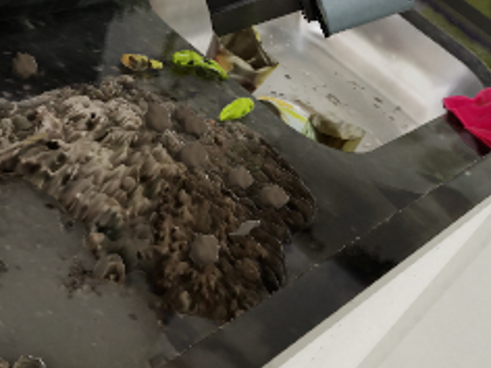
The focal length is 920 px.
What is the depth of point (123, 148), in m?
0.730
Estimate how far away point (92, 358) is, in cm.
61.7
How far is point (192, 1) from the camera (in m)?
1.190
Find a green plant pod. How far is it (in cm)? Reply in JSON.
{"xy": [192, 61], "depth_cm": 96.2}
